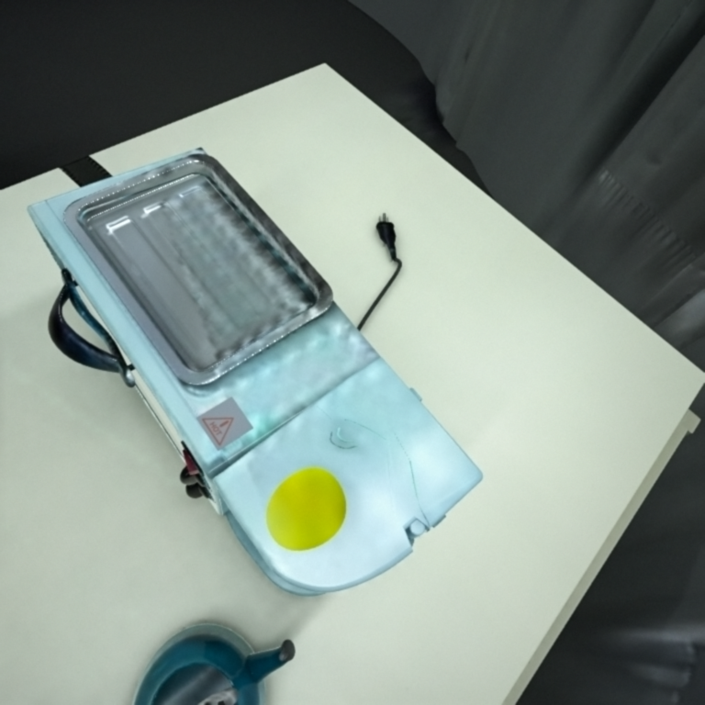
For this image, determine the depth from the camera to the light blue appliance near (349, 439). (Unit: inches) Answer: 15.5
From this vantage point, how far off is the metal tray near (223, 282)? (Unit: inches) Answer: 17.8
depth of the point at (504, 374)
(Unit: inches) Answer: 27.9
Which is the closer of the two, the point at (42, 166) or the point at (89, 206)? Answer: point at (89, 206)
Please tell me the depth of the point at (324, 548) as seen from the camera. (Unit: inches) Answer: 14.0
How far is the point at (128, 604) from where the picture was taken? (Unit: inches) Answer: 19.2
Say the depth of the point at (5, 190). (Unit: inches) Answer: 27.3
